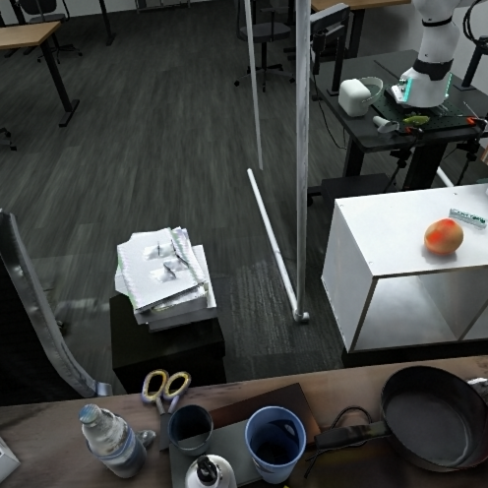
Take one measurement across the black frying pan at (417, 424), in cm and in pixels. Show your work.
True size: about 15.9 cm
Edge pixels: (402, 456), (419, 365)
Size in pixels = sqrt((419 - 402)^2 + (456 - 365)^2) = 93 px
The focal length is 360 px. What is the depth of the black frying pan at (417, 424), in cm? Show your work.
Distance = focal length * true size / size in pixels = 360 * 15.9 / 93 = 61.5 cm
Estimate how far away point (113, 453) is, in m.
0.53
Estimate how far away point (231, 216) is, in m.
2.35
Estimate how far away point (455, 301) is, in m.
0.98
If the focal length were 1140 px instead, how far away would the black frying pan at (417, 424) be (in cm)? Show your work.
Distance = focal length * true size / size in pixels = 1140 * 15.9 / 93 = 194.9 cm
